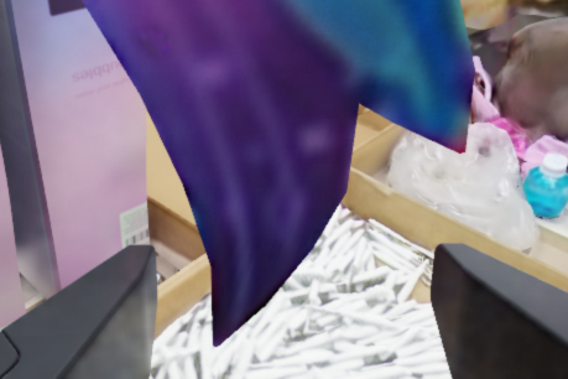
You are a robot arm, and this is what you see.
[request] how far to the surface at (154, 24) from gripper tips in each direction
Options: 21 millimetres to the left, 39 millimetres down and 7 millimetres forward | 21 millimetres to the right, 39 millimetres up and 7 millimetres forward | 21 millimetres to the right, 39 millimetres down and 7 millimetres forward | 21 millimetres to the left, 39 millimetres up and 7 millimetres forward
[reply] 21 millimetres to the left, 39 millimetres up and 7 millimetres forward
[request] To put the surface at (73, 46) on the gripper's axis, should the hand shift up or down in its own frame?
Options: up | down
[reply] down
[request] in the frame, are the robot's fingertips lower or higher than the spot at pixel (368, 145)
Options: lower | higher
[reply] lower
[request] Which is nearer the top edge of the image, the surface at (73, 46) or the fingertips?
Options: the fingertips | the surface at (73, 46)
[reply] the surface at (73, 46)
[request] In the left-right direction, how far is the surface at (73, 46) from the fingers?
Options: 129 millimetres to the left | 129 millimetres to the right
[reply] 129 millimetres to the left
